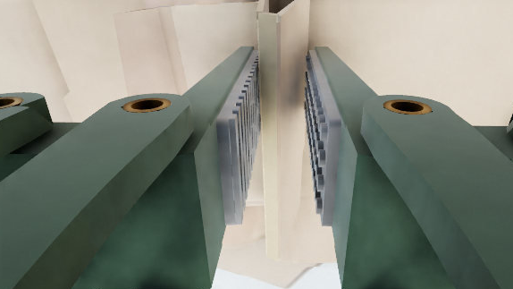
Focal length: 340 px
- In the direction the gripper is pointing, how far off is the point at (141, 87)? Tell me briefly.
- Still 1.1 cm.
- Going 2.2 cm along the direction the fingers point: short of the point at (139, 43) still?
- No.
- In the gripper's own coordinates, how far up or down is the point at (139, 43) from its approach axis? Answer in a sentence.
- Go 1.2 cm up.
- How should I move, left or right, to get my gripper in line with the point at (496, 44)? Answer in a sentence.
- I'm going with right.
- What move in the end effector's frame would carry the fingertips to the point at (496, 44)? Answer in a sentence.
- Go 7.7 cm right, 1.1 cm up and 1.5 cm forward.
